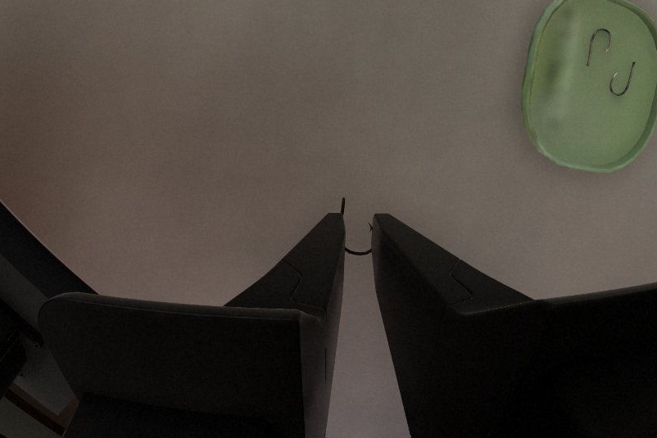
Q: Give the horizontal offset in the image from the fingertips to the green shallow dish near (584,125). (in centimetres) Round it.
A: 9 cm right
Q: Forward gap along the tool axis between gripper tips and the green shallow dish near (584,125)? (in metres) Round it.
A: Around 0.03 m
